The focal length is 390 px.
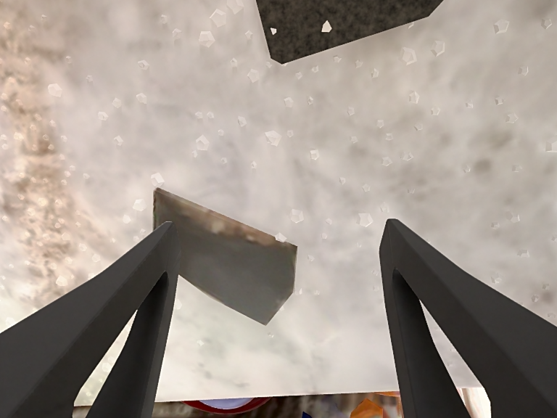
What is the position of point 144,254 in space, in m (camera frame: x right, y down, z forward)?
(-0.032, 0.011, 0.093)

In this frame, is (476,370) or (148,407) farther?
(148,407)

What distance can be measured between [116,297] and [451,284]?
66mm

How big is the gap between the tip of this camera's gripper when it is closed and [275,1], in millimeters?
96

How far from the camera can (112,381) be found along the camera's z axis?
9.7 cm

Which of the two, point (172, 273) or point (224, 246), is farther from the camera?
point (224, 246)

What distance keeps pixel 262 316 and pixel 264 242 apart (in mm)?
48

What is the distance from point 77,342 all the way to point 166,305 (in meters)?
0.045

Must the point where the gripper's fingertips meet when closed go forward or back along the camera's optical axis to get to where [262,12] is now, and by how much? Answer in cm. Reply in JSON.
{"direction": "forward", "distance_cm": 3.7}

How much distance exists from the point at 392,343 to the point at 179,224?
131mm

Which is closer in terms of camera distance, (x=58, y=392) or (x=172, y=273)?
(x=58, y=392)

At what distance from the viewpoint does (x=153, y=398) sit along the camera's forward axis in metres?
0.102

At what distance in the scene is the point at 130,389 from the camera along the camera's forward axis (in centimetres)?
9.6

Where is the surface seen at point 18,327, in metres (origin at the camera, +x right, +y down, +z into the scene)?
(-0.044, 0.020, 0.065)

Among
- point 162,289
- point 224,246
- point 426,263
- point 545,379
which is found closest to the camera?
point 545,379

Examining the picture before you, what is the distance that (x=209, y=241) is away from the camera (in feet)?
0.671

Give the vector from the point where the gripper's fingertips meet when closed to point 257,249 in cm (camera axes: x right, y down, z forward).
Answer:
(-1.1, 1.3, 8.1)

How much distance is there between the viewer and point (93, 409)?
9.4cm

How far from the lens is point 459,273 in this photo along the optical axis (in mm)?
81

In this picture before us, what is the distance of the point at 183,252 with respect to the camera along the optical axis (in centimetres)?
21.1

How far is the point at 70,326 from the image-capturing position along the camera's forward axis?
6.6cm

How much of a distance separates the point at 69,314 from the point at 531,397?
0.074 metres

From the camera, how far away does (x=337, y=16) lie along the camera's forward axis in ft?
0.493

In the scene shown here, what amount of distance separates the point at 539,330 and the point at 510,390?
0.013m

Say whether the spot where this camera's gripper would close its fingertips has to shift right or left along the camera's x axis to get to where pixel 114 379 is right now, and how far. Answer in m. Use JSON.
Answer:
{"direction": "left", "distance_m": 0.041}

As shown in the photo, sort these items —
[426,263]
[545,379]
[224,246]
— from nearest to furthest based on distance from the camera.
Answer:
[545,379] → [426,263] → [224,246]

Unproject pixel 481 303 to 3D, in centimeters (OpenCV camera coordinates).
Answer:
(3.7, 1.7, 7.0)
